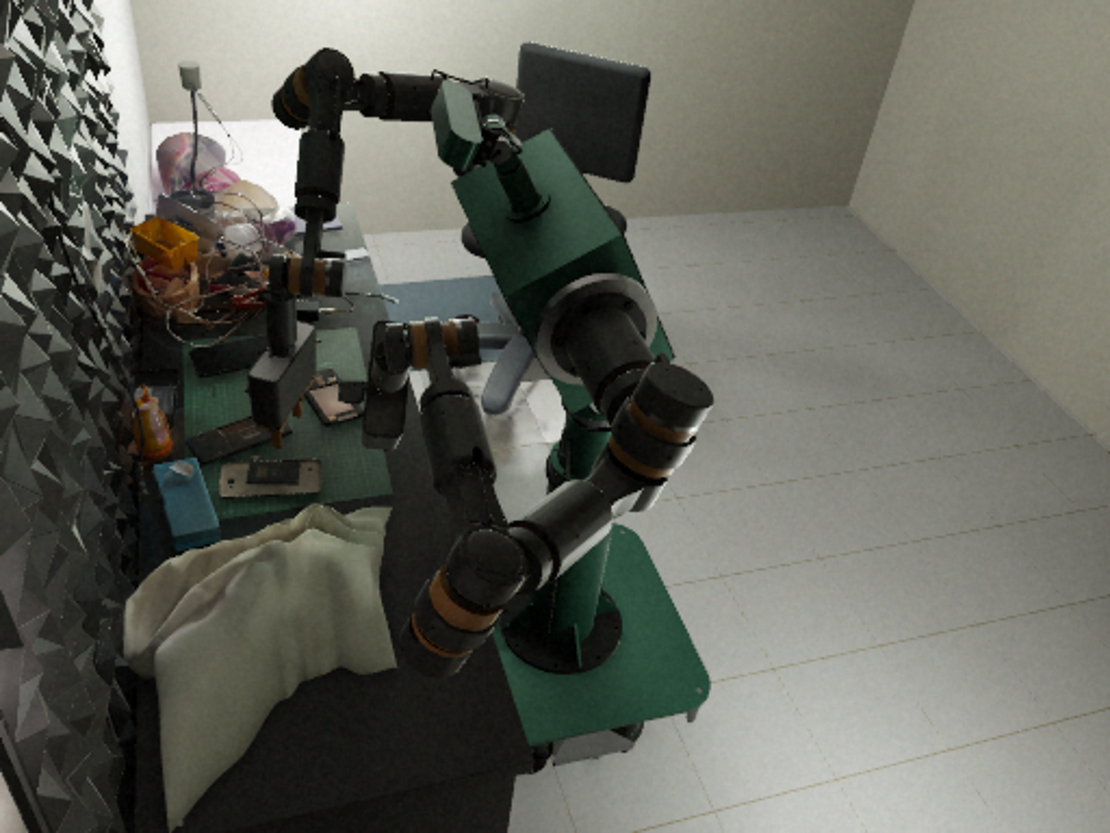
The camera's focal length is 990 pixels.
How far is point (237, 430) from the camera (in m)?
1.561
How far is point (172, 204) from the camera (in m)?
1.879
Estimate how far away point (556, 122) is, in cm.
282.6
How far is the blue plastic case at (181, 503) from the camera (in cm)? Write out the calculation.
Real span ≈ 6.2 cm
Endpoints: (165, 509), (209, 496)
Span in the image = √((209 - 165)² + (509 - 496)²) = 46 px
Depth = focal length · real span / span in the image = 990 · 6.2 / 46 = 133.4 cm
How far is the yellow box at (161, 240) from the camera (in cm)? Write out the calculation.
Real span ≈ 13.0 cm
Endpoints: (132, 226), (196, 258)
Span in the image = √((196 - 132)² + (258 - 226)²) = 72 px
Depth = focal length · real span / span in the image = 990 · 13.0 / 72 = 178.8 cm
